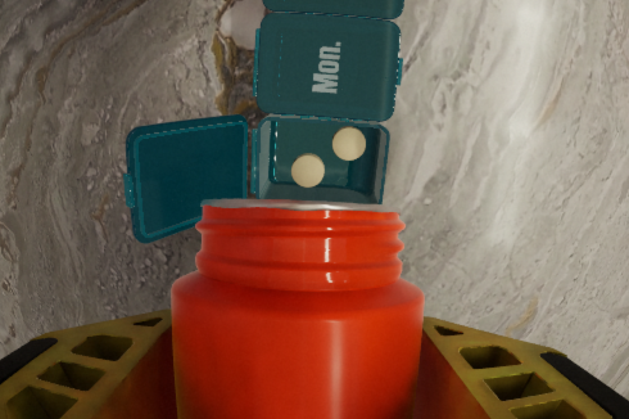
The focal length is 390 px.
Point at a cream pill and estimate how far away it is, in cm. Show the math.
Position in the image: (306, 178)
Edges: (308, 153), (308, 187)
Size in the image = 187 - 153 = 34 px
Physical size ≈ 1.1 cm
Depth = focal length · physical size / size in the image = 390 · 1.1 / 34 = 12.6 cm
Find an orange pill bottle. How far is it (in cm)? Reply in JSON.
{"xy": [308, 306], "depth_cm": 5.6}
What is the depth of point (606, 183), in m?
0.135
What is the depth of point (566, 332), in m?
0.161
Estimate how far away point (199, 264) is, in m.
0.068
